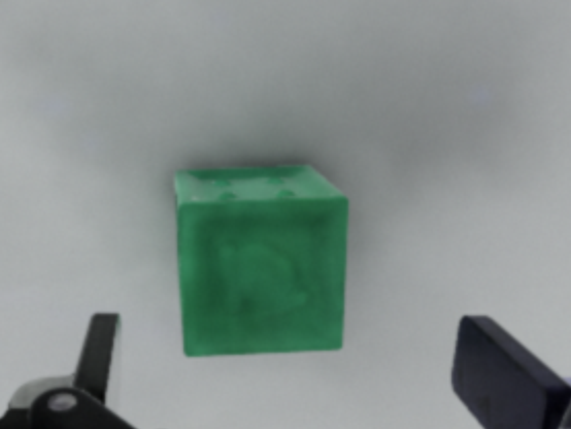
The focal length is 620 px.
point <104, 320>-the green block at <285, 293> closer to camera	Point <104, 320>.
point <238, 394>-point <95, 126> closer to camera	Point <95, 126>.
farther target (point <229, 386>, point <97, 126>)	Point <229, 386>.
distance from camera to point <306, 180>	9.0 inches.
